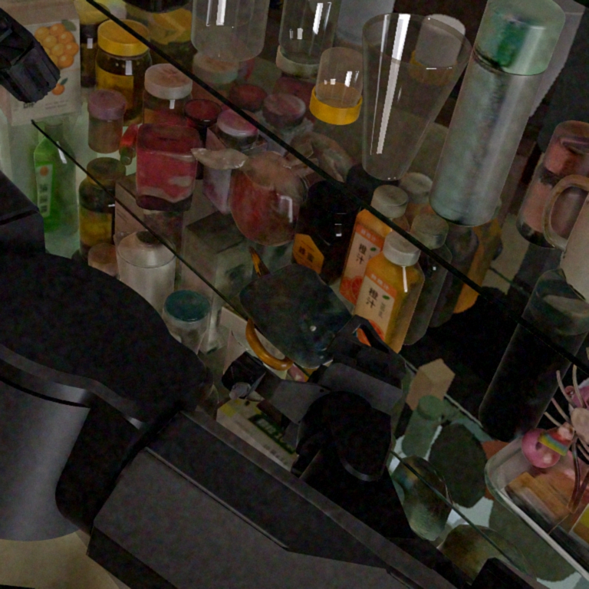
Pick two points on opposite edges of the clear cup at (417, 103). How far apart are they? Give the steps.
Physical span ≈ 12.5 cm
Edge pixels: (417, 14), (417, 151)
Apparent span = 151 - 14 = 137 px
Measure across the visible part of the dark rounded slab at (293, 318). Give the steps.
Physical span ≈ 9.9 cm
Edge pixels: (268, 339), (330, 288)
Apparent span = √((330 - 268)² + (339 - 288)²) = 80 px
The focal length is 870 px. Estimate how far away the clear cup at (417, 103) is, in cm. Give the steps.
Depth = focal length · physical span / apparent span = 870 · 12.5 / 137 = 79.4 cm
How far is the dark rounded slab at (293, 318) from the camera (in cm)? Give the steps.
Depth = focal length · physical span / apparent span = 870 · 9.9 / 80 = 107.7 cm
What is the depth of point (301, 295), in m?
1.03
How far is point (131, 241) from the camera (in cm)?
125.6
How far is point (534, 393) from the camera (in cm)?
90.8
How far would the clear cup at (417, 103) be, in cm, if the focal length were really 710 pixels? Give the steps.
Depth = focal length · physical span / apparent span = 710 · 12.5 / 137 = 64.8 cm
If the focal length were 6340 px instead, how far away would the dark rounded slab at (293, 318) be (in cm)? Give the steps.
Depth = focal length · physical span / apparent span = 6340 · 9.9 / 80 = 784.6 cm
